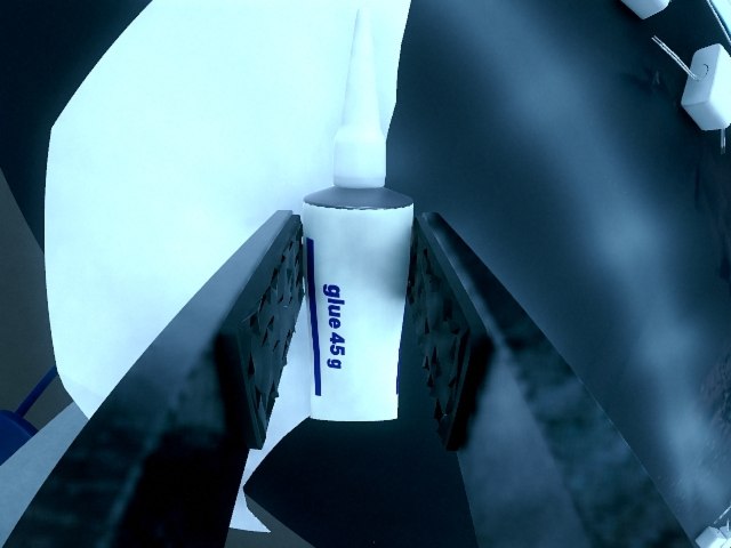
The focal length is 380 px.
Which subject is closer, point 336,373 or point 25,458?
point 336,373

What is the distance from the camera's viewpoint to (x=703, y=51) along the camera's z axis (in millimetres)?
103

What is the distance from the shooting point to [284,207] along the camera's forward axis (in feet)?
0.398

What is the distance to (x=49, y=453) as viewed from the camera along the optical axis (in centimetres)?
18.1

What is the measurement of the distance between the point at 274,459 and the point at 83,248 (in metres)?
0.119

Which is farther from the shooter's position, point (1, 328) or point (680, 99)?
point (1, 328)

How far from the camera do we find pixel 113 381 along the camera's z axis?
13.4 centimetres

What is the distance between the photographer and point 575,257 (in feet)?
0.427

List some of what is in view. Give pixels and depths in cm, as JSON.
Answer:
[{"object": "white block", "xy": [712, 82], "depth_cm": 9.6}]

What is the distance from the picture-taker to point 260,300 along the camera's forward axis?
0.173 ft

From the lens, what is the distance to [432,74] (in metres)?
0.116

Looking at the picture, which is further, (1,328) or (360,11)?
(1,328)

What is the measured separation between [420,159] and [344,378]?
0.075 metres

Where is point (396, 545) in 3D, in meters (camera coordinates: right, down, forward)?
(0.016, 0.141, 0.160)

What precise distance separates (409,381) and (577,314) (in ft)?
0.240

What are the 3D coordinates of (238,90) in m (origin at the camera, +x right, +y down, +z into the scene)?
(-0.043, -0.062, 0.112)

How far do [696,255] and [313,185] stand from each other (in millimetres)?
177

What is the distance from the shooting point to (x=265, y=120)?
11.5 centimetres
